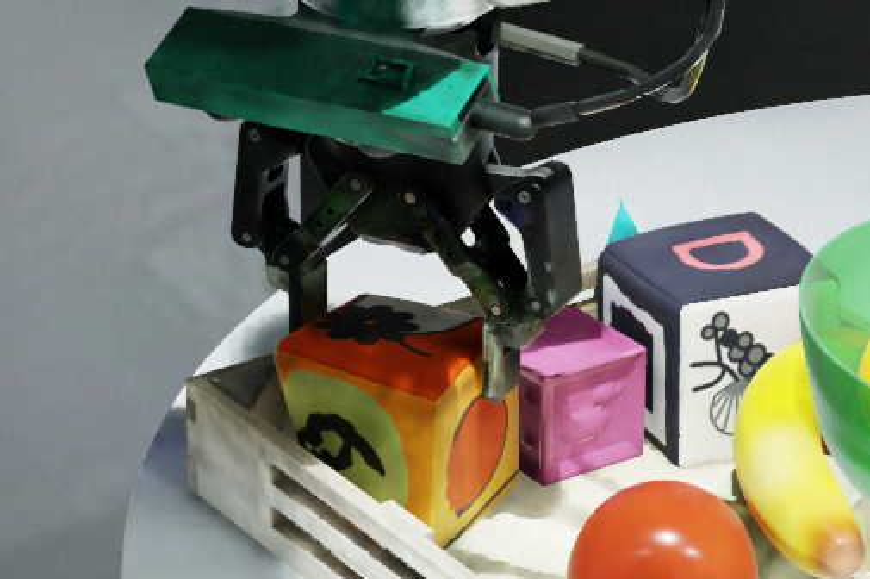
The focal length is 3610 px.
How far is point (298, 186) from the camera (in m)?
2.595
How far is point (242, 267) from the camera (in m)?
2.571
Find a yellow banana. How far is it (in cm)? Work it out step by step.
Pixel: (781, 443)
Endpoints: (740, 485), (824, 459)
Apparent size = sqrt((824 - 740)**2 + (485 - 459)**2) = 88 px
Physical size ~ 3.5 cm
Depth = focal length * physical size / apparent size = 3610 * 3.5 / 88 = 143.6 cm
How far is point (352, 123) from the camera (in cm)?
135.2
